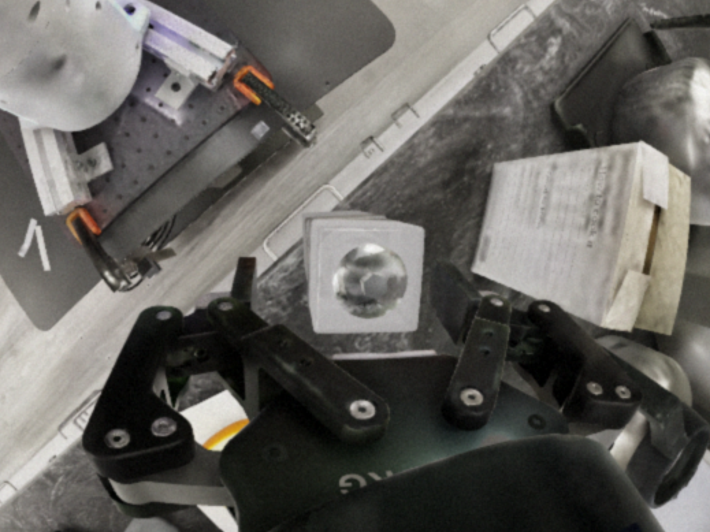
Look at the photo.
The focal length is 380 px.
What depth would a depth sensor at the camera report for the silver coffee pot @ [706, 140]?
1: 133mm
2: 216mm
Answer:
2
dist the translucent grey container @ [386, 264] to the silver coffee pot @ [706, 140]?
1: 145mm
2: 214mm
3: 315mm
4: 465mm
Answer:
3
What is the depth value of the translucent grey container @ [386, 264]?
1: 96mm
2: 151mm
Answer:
2
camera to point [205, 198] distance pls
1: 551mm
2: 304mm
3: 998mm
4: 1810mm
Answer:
3
